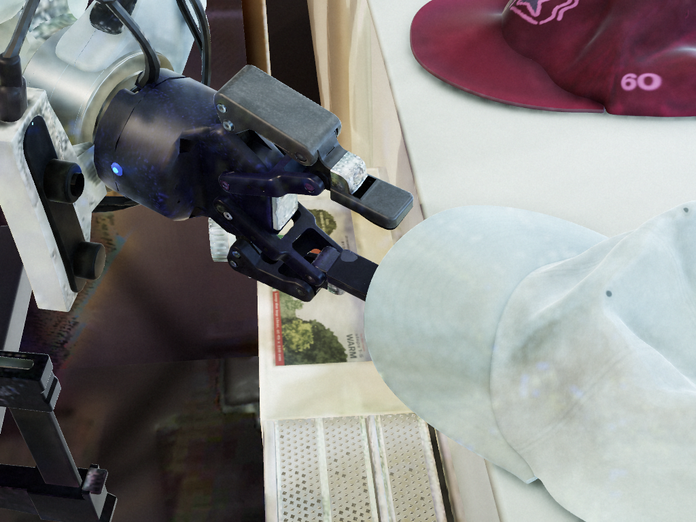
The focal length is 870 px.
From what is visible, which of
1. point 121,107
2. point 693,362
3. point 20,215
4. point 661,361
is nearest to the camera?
point 661,361

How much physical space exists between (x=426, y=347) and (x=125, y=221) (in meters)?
0.91

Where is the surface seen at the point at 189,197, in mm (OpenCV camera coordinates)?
(-89, -36, 490)

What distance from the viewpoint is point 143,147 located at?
0.46 m

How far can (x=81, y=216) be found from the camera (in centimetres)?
48.7

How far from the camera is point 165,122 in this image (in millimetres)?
460

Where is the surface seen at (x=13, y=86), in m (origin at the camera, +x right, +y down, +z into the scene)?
(-0.150, -0.078, 0.390)

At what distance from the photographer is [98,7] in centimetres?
47.4

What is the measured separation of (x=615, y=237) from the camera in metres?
0.42

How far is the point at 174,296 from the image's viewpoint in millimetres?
1354

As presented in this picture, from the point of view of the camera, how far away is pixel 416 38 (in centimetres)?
67.7

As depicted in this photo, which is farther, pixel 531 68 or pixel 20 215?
pixel 531 68

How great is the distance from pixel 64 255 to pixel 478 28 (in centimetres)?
37.1

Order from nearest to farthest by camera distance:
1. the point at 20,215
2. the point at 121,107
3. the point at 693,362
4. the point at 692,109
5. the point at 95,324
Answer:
the point at 693,362 < the point at 20,215 < the point at 121,107 < the point at 692,109 < the point at 95,324

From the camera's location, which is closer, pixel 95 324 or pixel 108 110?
pixel 108 110

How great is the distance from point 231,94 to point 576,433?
224 millimetres

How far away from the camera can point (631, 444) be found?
33.0 centimetres

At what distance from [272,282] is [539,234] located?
15.7 centimetres

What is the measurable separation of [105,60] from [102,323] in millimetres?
969

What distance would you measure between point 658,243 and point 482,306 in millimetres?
89

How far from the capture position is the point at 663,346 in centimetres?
36.9

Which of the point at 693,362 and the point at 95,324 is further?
the point at 95,324

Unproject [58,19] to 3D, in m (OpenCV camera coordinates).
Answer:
(-0.165, -0.138, 0.497)
